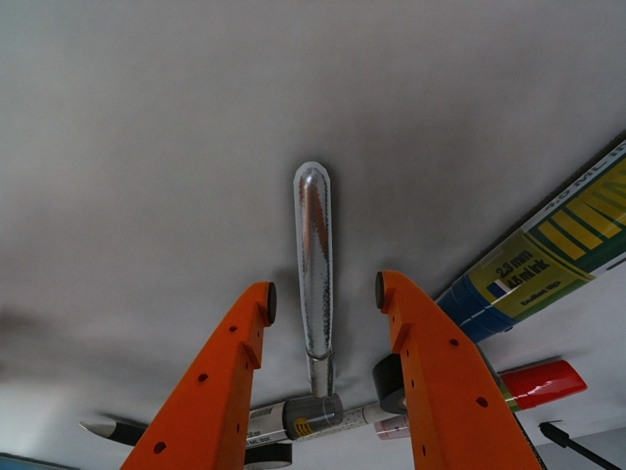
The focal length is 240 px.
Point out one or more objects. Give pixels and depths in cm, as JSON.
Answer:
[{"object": "blue marker", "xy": [573, 242], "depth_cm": 5.6}, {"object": "silver pen", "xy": [315, 211], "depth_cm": 5.2}]

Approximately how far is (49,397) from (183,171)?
0.169 meters

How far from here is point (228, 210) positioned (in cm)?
6.1

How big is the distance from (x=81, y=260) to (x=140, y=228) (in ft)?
0.077

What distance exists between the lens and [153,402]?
14.5cm

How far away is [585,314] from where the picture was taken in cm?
11.2

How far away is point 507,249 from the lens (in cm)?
6.7

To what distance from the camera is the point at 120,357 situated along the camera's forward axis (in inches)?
4.19

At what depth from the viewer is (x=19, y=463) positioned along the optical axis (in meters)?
0.204

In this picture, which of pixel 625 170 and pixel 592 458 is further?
pixel 592 458

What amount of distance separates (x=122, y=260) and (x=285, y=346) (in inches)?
2.91

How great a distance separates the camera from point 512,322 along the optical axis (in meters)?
0.070

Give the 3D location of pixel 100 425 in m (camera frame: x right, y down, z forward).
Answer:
(-0.131, 0.117, 0.147)

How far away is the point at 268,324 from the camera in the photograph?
0.209 ft

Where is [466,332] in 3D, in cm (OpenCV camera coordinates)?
(4.9, 3.1, 7.6)

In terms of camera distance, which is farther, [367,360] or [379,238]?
[367,360]

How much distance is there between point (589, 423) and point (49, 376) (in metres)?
0.544

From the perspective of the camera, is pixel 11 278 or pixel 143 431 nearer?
pixel 11 278
